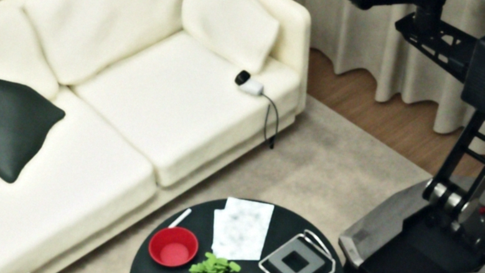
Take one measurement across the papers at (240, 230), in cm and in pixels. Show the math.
Physical span ≈ 17.6 cm
Opposite edges: (214, 226), (265, 235)
Span in pixels = √((265 - 214)² + (235 - 226)²) = 52 px
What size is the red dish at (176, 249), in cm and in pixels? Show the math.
Physical span ≈ 14.4 cm
Opposite edges: (158, 231), (187, 261)
Span in pixels = √((187 - 158)² + (261 - 231)²) = 42 px
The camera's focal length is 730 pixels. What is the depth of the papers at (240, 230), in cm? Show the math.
Distance from the camera = focal length × physical span / span in pixels = 730 × 17.6 / 52 = 247.1 cm
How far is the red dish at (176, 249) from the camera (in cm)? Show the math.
Distance from the camera = focal length × physical span / span in pixels = 730 × 14.4 / 42 = 250.3 cm
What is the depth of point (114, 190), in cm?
267.1
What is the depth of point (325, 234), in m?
2.986
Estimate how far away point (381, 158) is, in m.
3.255
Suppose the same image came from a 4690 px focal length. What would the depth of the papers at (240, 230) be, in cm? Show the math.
Distance from the camera = focal length × physical span / span in pixels = 4690 × 17.6 / 52 = 1587.4 cm
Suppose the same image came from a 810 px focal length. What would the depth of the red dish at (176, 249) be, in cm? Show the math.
Distance from the camera = focal length × physical span / span in pixels = 810 × 14.4 / 42 = 277.7 cm
